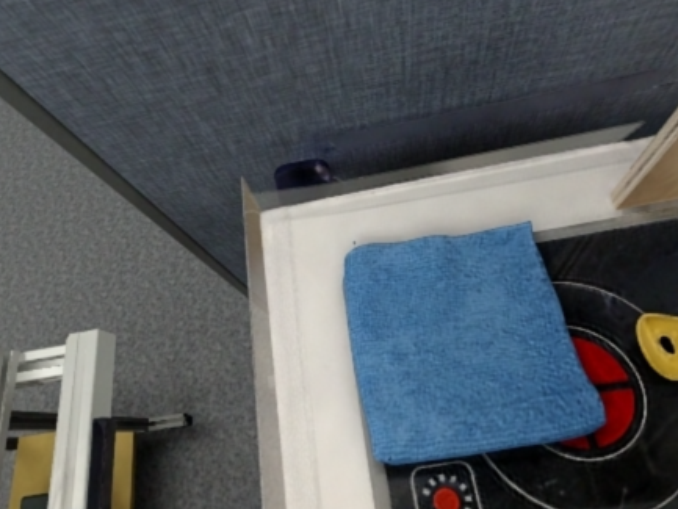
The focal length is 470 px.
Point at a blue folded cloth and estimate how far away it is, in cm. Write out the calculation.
Position in the image: (431, 389)
Edge pixels: (455, 236), (489, 452)
Apparent size = √((489 - 455)² + (452 - 236)²) = 219 px
Actual size ≈ 10.7 cm
Distance from the camera = focal length · actual size / apparent size = 470 · 10.7 / 219 = 23.0 cm
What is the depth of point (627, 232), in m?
0.251
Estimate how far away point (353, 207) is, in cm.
29.3
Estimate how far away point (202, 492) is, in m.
0.827
